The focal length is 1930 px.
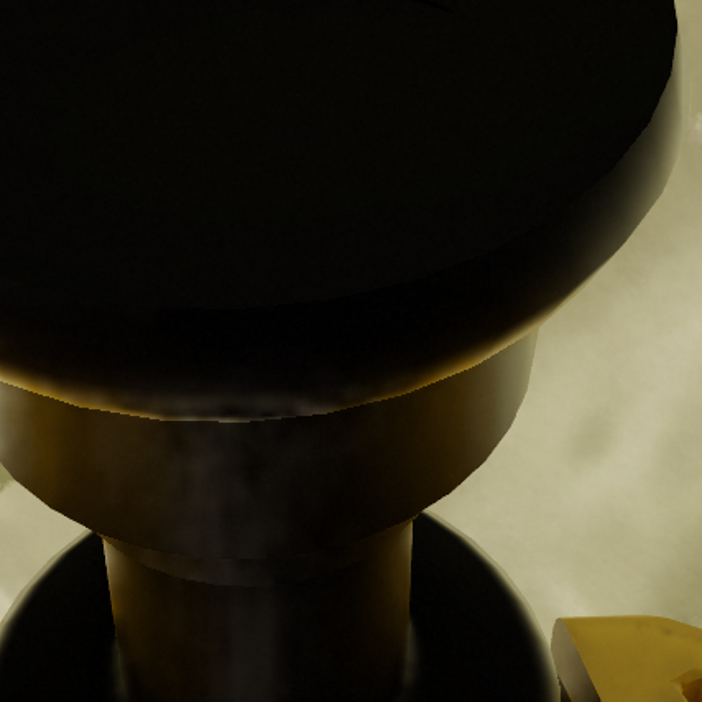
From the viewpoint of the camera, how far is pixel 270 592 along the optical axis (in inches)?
2.45

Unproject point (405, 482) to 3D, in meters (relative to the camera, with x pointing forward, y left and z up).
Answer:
(0.055, -0.002, -0.004)

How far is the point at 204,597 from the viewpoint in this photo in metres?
0.06

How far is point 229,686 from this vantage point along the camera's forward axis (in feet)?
0.22

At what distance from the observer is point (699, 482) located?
276 millimetres

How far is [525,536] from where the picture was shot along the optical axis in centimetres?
30.2

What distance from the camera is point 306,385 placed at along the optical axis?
0.04m

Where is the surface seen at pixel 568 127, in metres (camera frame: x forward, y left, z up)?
(0.048, -0.005, 0.006)

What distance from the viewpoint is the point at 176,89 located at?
50 mm

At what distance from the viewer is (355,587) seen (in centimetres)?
6.4

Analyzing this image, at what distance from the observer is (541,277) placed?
0.151 ft

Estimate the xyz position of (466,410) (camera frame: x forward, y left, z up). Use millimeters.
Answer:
(54, -3, -2)
